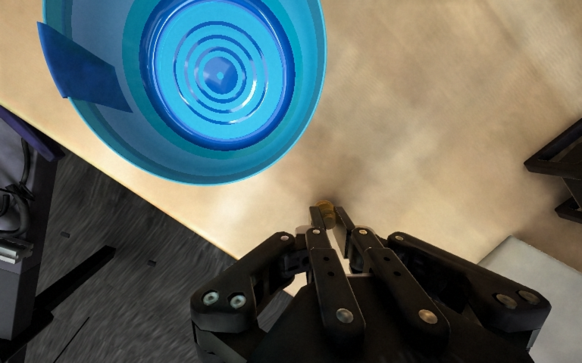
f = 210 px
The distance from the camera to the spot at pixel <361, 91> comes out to 0.150 m.
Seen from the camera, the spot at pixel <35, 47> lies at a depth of 0.136 m.
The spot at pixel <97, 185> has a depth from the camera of 1.139 m.
